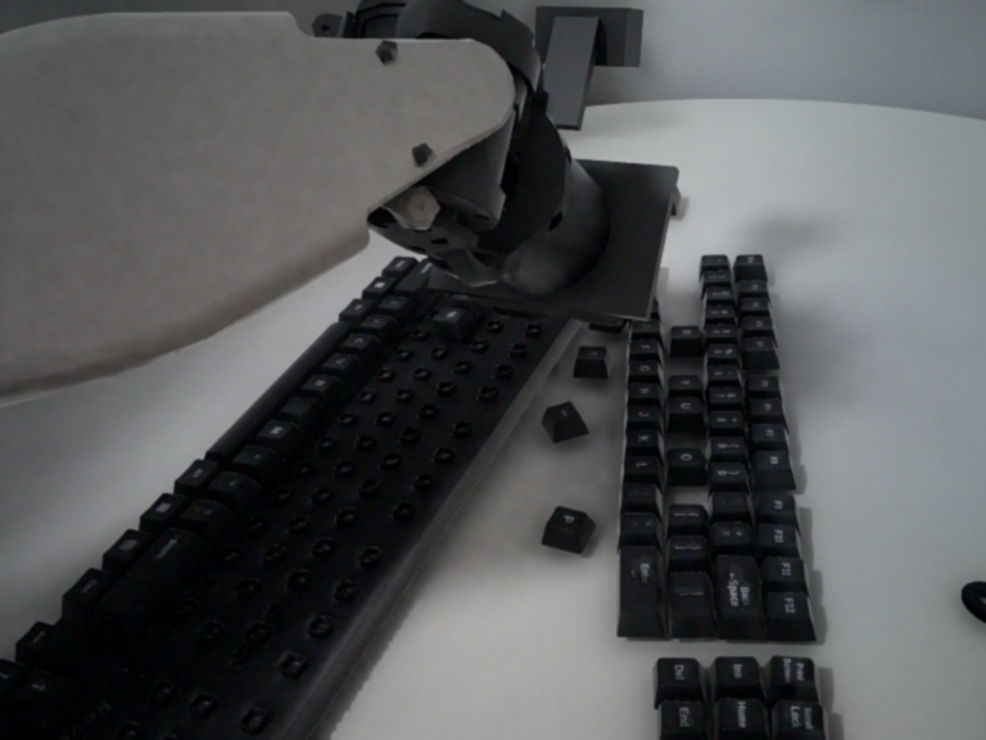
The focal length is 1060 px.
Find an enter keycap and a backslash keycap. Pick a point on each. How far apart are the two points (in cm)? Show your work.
Enter keycap: at (641, 599), depth: about 40.1 cm
Backslash keycap: at (687, 623), depth: about 39.3 cm
Difference in the image plane: about 1.8 cm
Depth difference = 40.1 - 39.3 = 0.8 cm
Straight-line distance = sqrt(difference in the image plane^2 + depth difference^2) = sqrt(1.8^2 + 0.8^2) = 2.0 cm
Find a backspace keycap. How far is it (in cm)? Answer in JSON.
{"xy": [736, 607], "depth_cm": 39.3}
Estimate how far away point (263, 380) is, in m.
0.572
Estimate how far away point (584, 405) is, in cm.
52.5
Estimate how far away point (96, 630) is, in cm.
42.3
